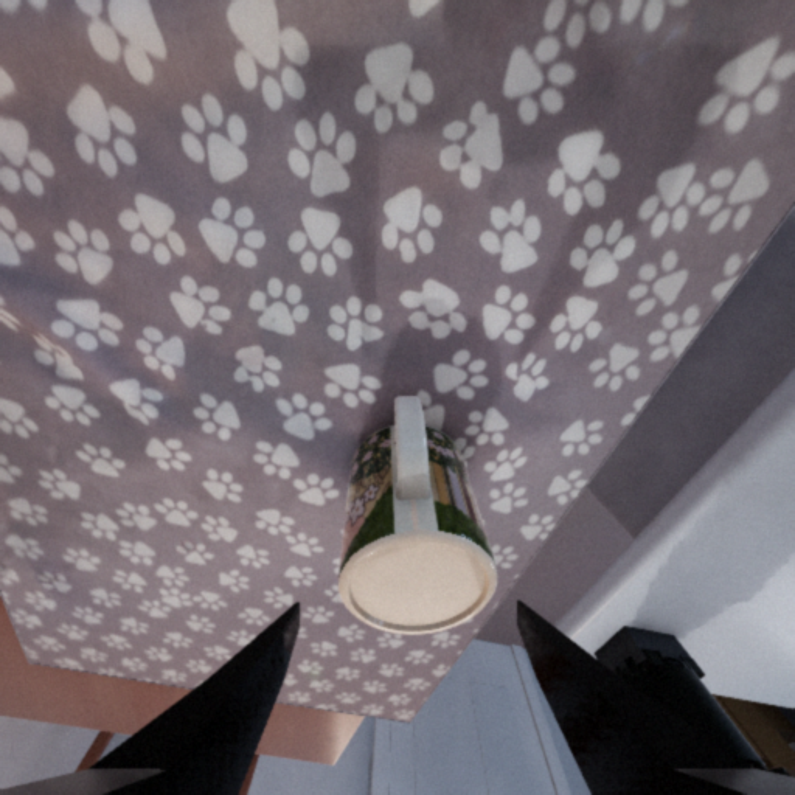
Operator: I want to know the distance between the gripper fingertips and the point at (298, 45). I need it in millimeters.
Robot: Something like 242 millimeters.
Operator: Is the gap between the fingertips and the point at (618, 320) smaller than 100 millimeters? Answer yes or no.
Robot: no
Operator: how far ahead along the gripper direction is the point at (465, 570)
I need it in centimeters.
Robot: Looks like 0.6 centimeters.
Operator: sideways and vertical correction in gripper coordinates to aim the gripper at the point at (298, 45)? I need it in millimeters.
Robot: The gripper should go 46 millimeters left and 237 millimeters up.
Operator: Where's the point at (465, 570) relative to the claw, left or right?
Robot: Going by the photo, right.
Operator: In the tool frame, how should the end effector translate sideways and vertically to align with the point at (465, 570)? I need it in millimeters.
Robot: To center the point at (465, 570) on the tool axis, the gripper moves 25 millimeters right and 14 millimeters up.
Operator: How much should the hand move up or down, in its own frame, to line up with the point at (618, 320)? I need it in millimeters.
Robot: In the gripper's frame, the vertical correction needed to align with the point at (618, 320) is 134 millimeters up.
